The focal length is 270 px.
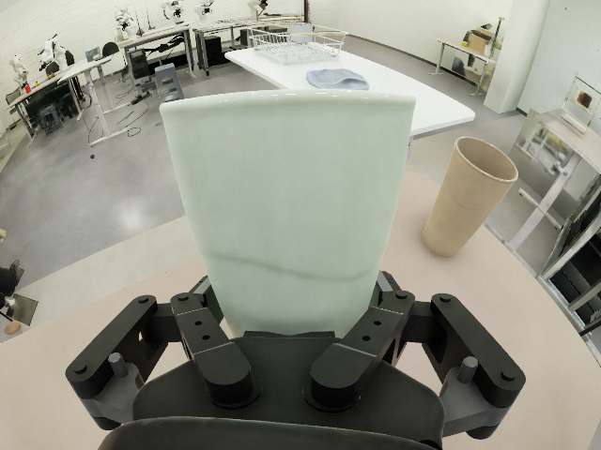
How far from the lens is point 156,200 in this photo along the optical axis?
1.744m

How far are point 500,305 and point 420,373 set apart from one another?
0.169m

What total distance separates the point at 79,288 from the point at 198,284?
1.759 m

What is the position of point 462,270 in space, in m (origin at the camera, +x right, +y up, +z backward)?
(0.236, -0.066, -0.340)

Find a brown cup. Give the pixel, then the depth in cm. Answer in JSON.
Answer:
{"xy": [472, 166], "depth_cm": 23.9}

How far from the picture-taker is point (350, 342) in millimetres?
70

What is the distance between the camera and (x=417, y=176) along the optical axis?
0.478 meters

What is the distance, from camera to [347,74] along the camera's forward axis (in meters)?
0.848

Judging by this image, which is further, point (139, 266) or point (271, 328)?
point (139, 266)

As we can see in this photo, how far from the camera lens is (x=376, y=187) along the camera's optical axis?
0.223 feet

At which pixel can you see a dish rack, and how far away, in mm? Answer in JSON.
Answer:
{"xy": [300, 29], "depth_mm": 1090}

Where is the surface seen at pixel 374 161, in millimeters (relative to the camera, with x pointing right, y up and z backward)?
(18, 16, -63)

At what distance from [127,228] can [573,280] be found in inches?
114.59

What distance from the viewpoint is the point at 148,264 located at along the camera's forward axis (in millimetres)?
1390

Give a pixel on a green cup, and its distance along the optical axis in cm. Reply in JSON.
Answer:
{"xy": [251, 201], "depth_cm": 6.3}

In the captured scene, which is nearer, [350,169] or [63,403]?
[350,169]

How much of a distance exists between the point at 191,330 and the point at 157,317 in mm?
35

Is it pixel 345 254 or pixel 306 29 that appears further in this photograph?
pixel 306 29

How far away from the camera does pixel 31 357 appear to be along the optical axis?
0.213 meters

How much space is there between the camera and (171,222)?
5.274 ft
